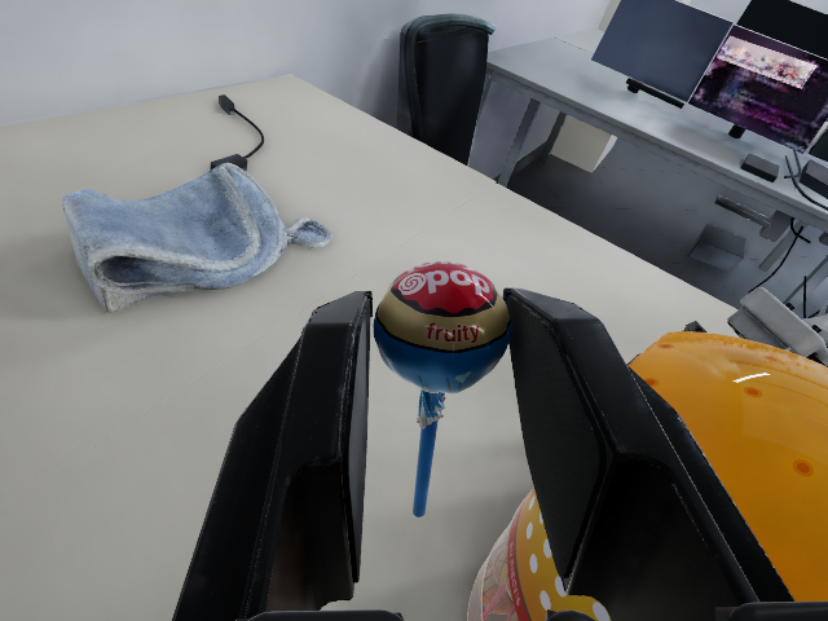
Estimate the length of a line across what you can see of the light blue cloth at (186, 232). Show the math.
Real size ≈ 18.3 cm
Edges: (75, 256), (278, 213)
Apparent size = sqrt((278 - 75)^2 + (256 - 213)^2) = 208 px
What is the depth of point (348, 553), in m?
0.065
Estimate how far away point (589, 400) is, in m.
0.062
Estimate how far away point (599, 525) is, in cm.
6.1
